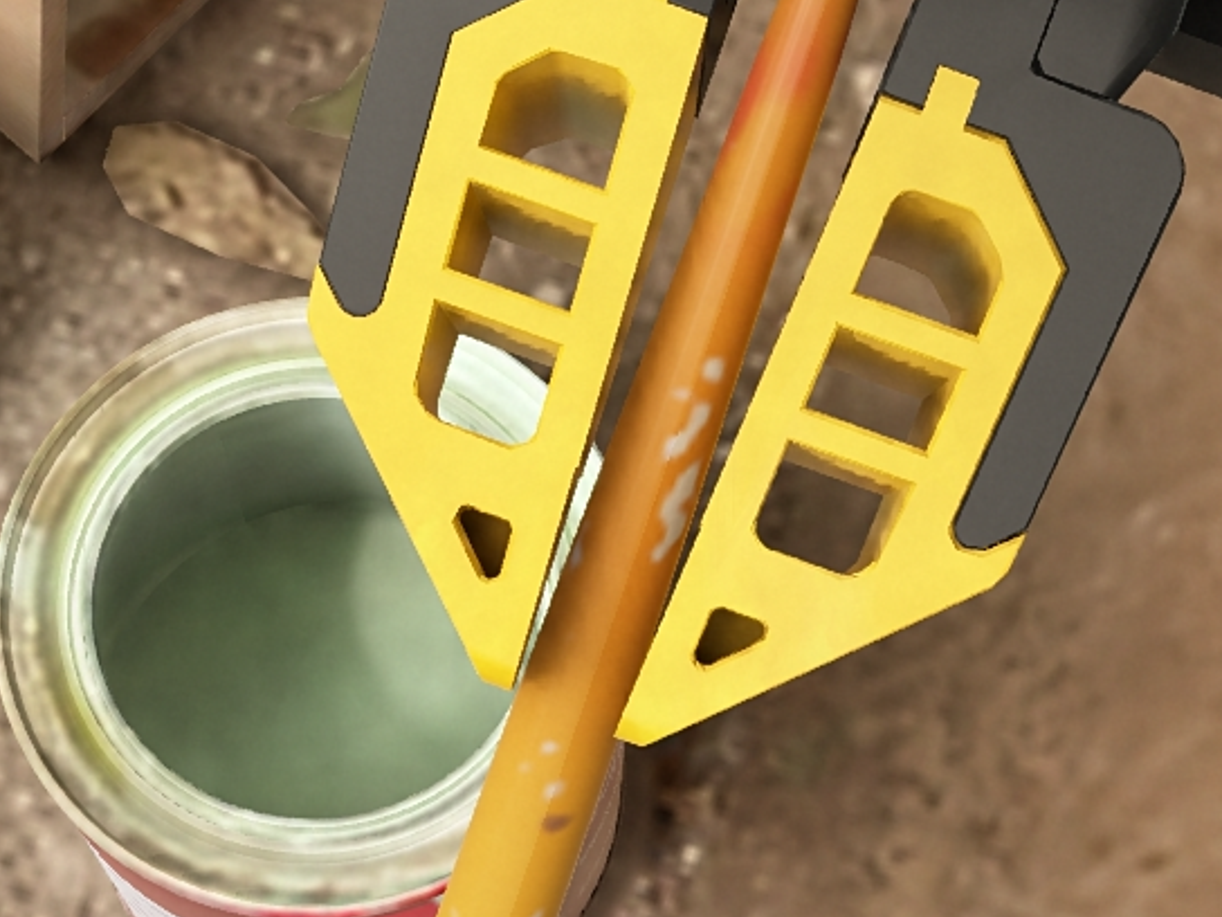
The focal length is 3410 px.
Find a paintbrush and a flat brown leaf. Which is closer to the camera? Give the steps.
Paintbrush: pixel (582, 695), depth ≈ 30.4 cm
Flat brown leaf: pixel (228, 210), depth ≈ 80.1 cm
Depths: 30.4 < 80.1
Answer: paintbrush
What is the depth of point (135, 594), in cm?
74.0
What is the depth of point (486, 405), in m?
0.643
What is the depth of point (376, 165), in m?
0.278
